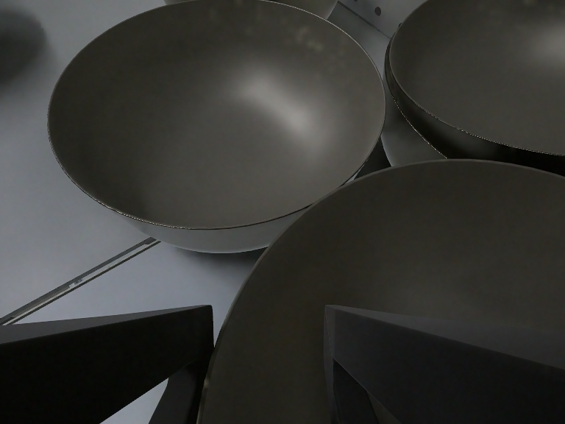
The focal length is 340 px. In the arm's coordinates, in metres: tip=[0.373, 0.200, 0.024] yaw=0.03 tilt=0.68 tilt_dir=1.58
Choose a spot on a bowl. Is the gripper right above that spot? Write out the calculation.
Bowl: pixel (125, 124)
Where the gripper would land: (269, 345)
Offset right in the picture ≈ -0.069 m
Offset up in the picture ≈ 0.098 m
Picture right, in the arm's axes = (cos(yaw), sin(yaw)) = (cos(0.03), sin(0.03)) = (1.000, 0.030)
Picture up, in the arm's axes = (-sin(yaw), cos(yaw)) = (-0.030, 1.000)
Move = offset right · picture right + offset up · picture up = -0.069 · (1.000, 0.030) + 0.098 · (-0.030, 1.000) = (-0.072, 0.096) m
Target = tip + move = (0.373, 0.200) + (-0.072, 0.096) = (0.301, 0.296) m
Distance to move = √((-0.072)² + 0.096²) = 0.120 m
Lined up (within 0.02 m)? 0.120 ≥ 0.02, so no
